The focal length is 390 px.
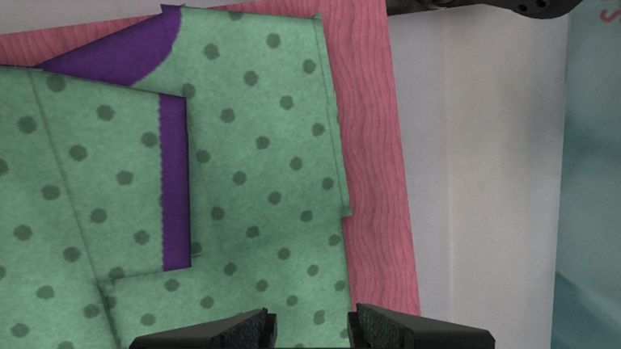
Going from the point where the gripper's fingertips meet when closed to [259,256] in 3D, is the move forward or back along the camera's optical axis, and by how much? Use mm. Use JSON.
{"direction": "forward", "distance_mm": 81}

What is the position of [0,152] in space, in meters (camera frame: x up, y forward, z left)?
(0.011, 0.195, 0.155)

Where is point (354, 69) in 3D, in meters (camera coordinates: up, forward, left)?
(0.068, 0.254, -0.029)

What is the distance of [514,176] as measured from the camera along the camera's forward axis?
42.9 centimetres

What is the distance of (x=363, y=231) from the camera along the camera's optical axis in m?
0.281

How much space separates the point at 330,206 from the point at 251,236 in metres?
0.055

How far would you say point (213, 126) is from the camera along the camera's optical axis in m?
0.225

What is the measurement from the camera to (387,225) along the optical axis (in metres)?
0.287

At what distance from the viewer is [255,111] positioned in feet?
0.757

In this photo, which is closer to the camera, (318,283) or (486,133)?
(318,283)

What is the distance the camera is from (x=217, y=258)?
0.246 meters

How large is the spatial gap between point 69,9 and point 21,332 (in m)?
0.210

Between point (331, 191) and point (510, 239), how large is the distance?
0.293 meters

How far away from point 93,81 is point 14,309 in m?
0.131

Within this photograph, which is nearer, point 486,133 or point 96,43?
point 96,43

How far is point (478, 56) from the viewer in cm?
38.3

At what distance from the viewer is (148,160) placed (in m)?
0.217

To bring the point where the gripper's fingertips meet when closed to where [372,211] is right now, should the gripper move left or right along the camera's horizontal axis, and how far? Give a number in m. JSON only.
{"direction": "right", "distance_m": 0.043}

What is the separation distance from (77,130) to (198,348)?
0.519 ft

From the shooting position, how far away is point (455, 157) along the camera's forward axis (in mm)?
399

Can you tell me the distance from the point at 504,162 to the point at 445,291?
0.154 meters

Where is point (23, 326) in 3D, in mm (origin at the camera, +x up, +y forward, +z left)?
(-84, 215, 158)

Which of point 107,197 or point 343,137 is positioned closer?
point 107,197

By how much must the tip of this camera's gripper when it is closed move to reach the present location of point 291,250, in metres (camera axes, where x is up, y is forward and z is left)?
(0.015, 0.087, 0.013)

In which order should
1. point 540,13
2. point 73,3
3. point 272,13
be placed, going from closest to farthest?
point 272,13, point 540,13, point 73,3

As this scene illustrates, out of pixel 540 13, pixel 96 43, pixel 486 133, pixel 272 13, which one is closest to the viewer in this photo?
pixel 96 43

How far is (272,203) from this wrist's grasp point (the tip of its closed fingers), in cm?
9.0
